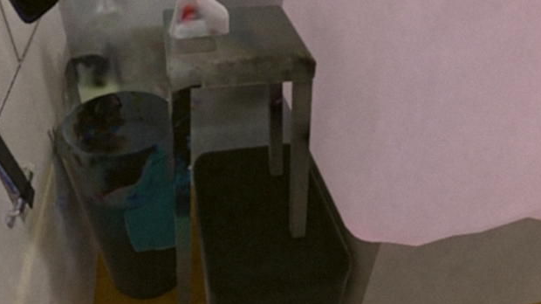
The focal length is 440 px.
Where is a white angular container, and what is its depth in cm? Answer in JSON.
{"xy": [194, 15], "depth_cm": 66.1}
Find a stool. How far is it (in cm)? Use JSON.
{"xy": [219, 58], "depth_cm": 69.8}
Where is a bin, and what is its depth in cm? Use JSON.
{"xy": [106, 180], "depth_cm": 81.6}
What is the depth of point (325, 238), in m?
0.97
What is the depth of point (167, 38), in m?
0.75
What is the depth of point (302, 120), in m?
0.78
